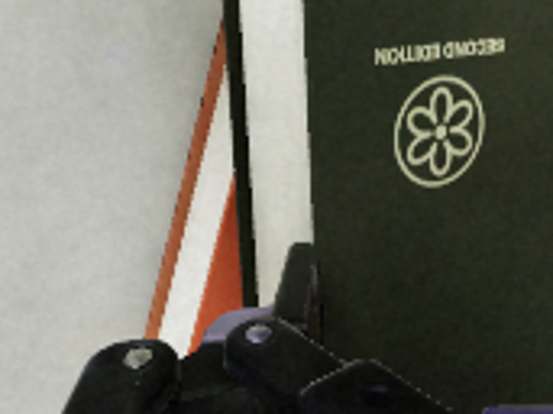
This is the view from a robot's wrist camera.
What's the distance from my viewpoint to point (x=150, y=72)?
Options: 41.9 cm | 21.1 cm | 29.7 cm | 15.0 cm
21.1 cm
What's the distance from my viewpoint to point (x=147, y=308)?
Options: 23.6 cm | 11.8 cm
23.6 cm
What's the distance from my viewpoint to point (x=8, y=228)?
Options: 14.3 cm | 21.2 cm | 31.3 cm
21.2 cm
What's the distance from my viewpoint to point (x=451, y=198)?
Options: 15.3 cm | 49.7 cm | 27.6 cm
15.3 cm
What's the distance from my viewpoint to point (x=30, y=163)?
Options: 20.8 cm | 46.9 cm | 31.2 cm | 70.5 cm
20.8 cm
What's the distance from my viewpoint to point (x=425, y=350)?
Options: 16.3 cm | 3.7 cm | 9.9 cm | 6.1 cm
16.3 cm
